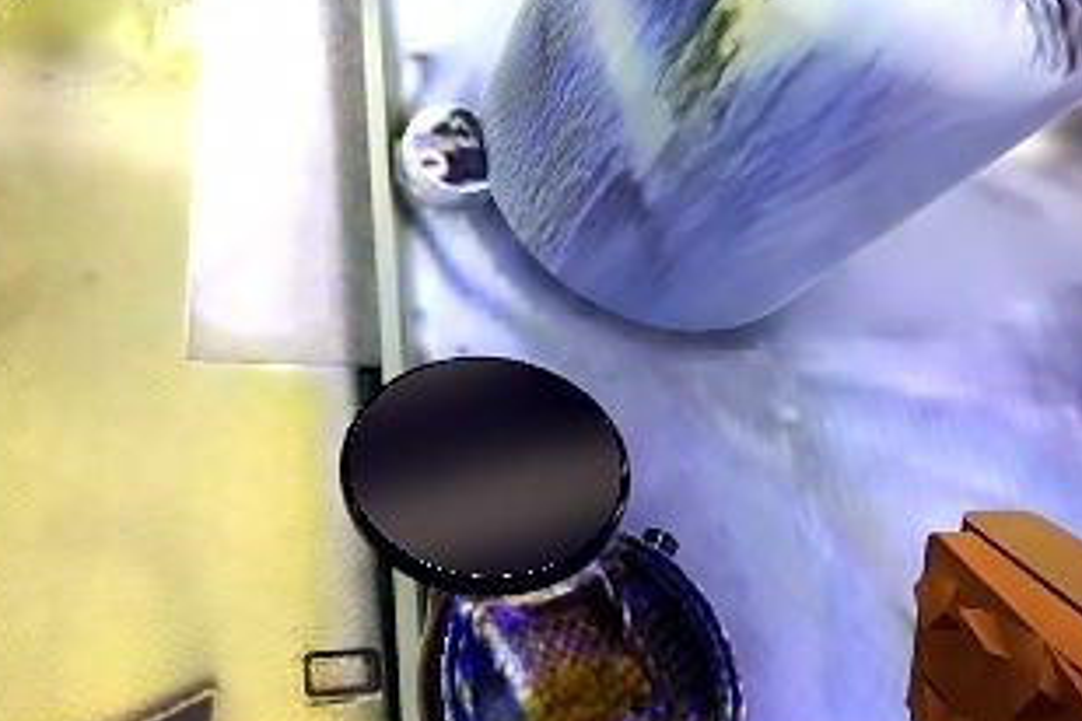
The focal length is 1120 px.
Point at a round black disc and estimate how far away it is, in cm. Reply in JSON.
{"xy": [414, 477], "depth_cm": 16.9}
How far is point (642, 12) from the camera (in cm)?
14.6
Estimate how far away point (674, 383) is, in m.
0.200
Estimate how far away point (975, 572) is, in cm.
5.7
